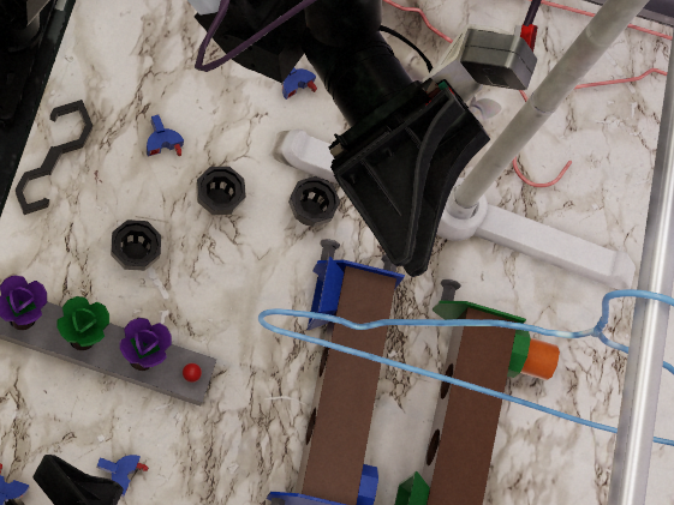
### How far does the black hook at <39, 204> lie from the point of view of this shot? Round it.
Roughly 1.21 m from the viewpoint.

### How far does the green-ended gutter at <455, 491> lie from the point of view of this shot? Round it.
Roughly 1.15 m from the viewpoint.

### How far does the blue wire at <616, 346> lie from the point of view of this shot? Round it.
Roughly 0.79 m from the viewpoint.

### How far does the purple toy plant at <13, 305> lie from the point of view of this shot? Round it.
Roughly 1.11 m from the viewpoint.

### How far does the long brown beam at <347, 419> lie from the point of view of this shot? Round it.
Roughly 1.15 m from the viewpoint.

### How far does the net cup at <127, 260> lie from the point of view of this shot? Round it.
Roughly 1.18 m from the viewpoint.

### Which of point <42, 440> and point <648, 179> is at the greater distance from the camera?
Point <648, 179> is the more distant one.

